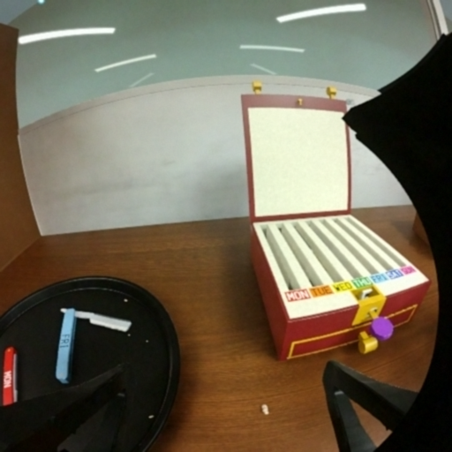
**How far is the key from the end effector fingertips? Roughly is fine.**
19 cm.

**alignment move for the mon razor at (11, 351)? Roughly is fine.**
32 cm to the left, 13 cm down.

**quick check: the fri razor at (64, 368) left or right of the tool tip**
Left.

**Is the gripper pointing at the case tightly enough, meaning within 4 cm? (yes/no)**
No.

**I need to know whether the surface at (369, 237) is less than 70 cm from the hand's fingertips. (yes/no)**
Yes.

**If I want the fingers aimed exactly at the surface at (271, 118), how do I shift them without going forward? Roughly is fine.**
8 cm to the right, 22 cm up.

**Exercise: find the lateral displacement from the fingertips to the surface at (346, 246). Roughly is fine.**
19 cm to the right.

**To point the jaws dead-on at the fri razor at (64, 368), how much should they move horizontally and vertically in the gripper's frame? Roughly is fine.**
20 cm to the left, 12 cm down.

